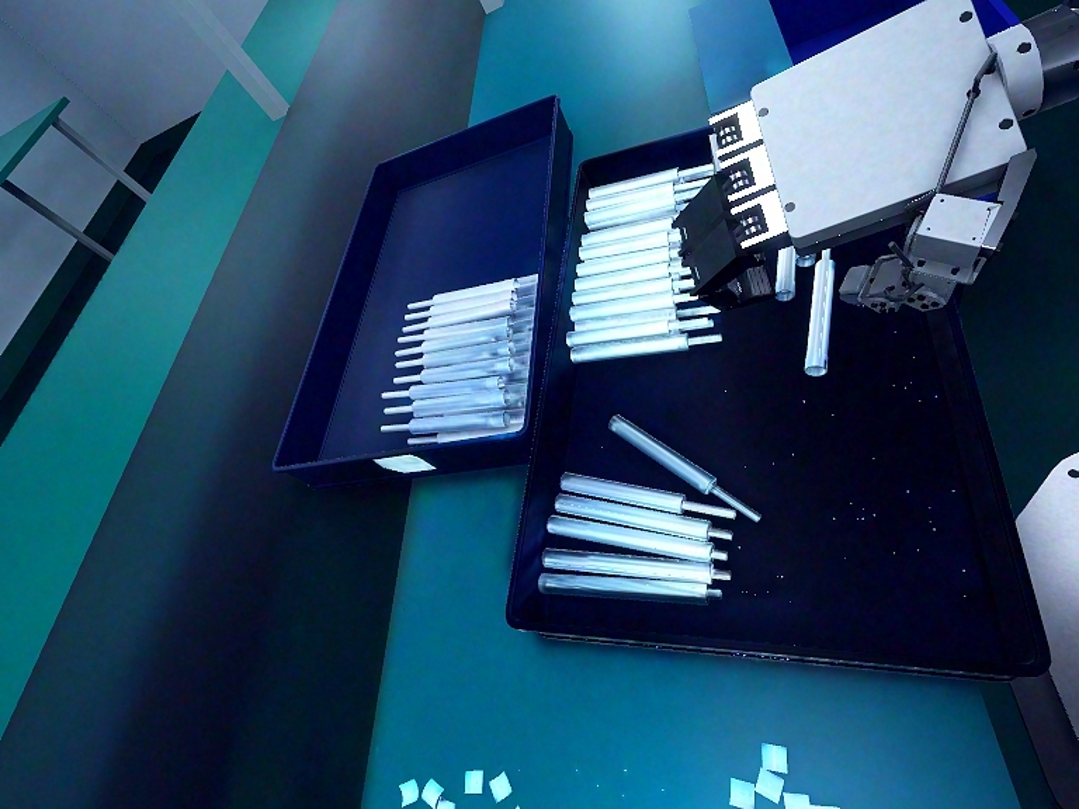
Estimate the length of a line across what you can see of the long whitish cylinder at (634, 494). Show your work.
Physical size ≈ 14.9 cm
Edges: (560, 480), (735, 515)
Size in the image = sqrt((735 - 560)^2 + (515 - 480)^2) = 178 px
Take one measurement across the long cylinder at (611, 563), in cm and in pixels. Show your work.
Physical size ≈ 14.8 cm
Edges: (542, 558), (730, 574)
Size in the image = sqrt((730 - 542)^2 + (574 - 558)^2) = 189 px
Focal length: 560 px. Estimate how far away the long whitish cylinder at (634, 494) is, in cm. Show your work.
Depth = focal length * physical size / size in the image = 560 * 14.9 / 178 = 46.9 cm
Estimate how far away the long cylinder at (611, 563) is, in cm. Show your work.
Depth = focal length * physical size / size in the image = 560 * 14.8 / 189 = 43.9 cm
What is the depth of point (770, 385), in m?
0.48
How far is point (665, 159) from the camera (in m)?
0.64
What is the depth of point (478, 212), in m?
0.79
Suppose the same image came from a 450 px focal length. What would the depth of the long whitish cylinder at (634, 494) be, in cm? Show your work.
Depth = focal length * physical size / size in the image = 450 * 14.9 / 178 = 37.7 cm
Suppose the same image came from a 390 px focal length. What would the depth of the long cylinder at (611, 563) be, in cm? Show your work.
Depth = focal length * physical size / size in the image = 390 * 14.8 / 189 = 30.5 cm
